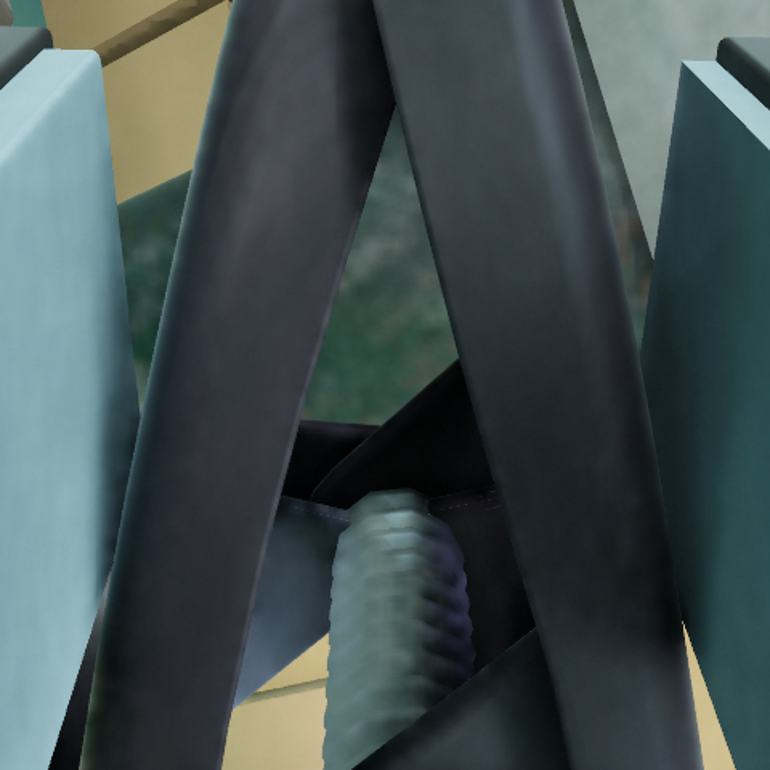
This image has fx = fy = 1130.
axial distance tip to the spot at column 636, row 148 (inches) = 5.4
Cam-frame end effector up/down to face the spot at column 488, row 621 = down
gripper advance needed to reach the spot at column 488, row 621 (inches) = 1.0
the spot at column 636, row 148 L/R of the jaws = right
the spot at column 488, row 621 lateral displacement from the fingertips (inches; use signs: + is right) = +0.4
